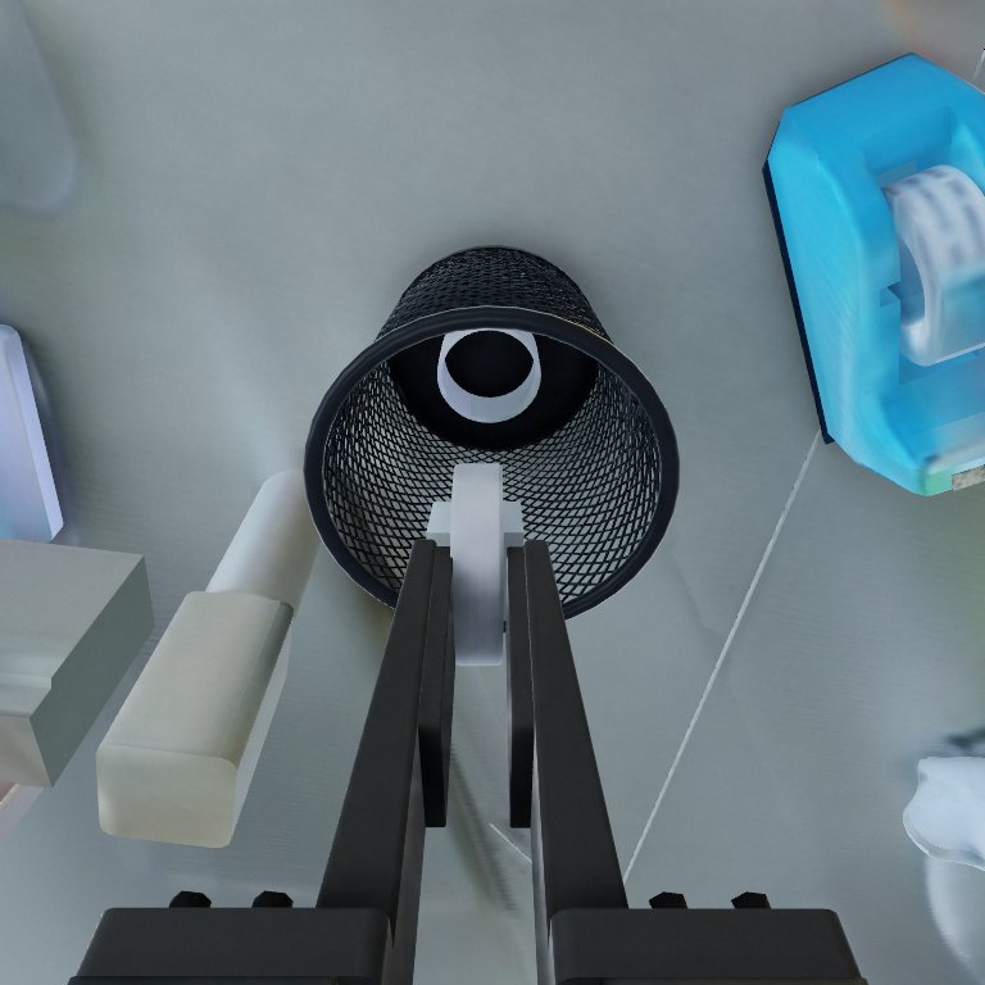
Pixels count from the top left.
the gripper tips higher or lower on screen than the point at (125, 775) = higher
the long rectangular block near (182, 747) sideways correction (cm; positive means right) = -6.9
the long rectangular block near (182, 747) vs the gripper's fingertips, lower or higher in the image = lower
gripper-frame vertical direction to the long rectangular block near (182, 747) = down
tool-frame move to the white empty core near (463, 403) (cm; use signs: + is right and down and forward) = -0.8, 2.2, 13.0
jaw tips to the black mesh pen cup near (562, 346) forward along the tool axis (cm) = 14.2
